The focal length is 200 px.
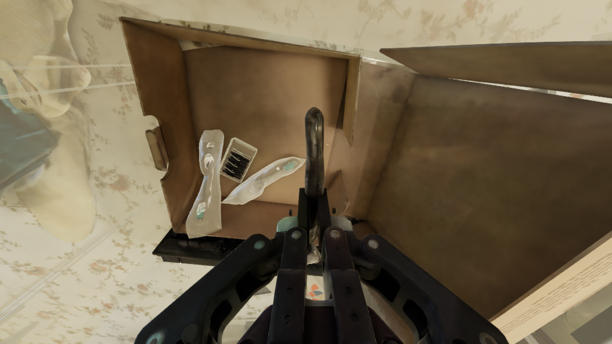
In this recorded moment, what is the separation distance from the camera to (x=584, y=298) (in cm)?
16.4

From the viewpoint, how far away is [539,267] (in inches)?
7.38

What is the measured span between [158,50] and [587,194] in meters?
0.446

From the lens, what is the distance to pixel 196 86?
31.5 centimetres

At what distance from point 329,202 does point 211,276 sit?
291mm

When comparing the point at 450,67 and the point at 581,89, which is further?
the point at 450,67

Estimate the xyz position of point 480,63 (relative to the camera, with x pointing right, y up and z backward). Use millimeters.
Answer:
(149, 93, -171)

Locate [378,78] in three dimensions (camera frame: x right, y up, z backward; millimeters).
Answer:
(107, 138, -296)

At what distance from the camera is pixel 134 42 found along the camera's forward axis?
21.4 centimetres

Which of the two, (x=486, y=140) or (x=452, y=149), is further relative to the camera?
(x=452, y=149)

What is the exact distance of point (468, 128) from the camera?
0.747ft

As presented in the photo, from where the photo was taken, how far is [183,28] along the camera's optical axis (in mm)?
197

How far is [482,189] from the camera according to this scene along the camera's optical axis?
22.2 cm

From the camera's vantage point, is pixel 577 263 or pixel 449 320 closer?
pixel 449 320

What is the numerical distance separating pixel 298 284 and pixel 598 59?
7.77 inches

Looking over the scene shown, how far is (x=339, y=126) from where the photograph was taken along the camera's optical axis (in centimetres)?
34.0

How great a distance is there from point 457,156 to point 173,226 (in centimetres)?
41.5
